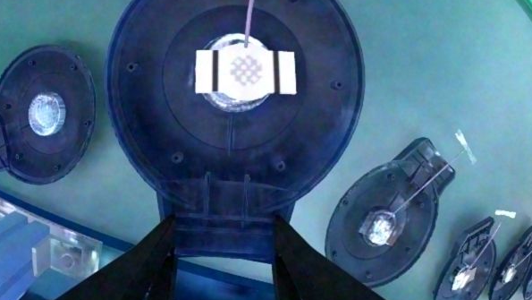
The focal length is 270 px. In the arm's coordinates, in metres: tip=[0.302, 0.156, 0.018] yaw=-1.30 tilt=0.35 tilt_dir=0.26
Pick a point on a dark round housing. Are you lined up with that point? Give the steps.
Dark round housing: pixel (462, 264)
Where the gripper would land: (226, 181)
Error right in the image ~ 0.262 m
Error up in the image ~ -0.088 m
Image right, in the arm's axes = (cos(yaw), sin(yaw)) = (cos(-1.30), sin(-1.30)) = (0.267, -0.964)
Image up, in the arm's axes = (-sin(yaw), cos(yaw)) = (0.964, 0.267)
Move = error right * image right + error up * image up = 0.262 * (0.267, -0.964) + (-0.088) * (0.964, 0.267) = (-0.015, -0.276) m
Target = tip + move = (0.302, 0.156) + (-0.015, -0.276) = (0.287, -0.120) m
Distance to move = sqrt((-0.015)**2 + (-0.276)**2) = 0.276 m
Lined up (within 0.02 m)? 0.276 >= 0.02, so no
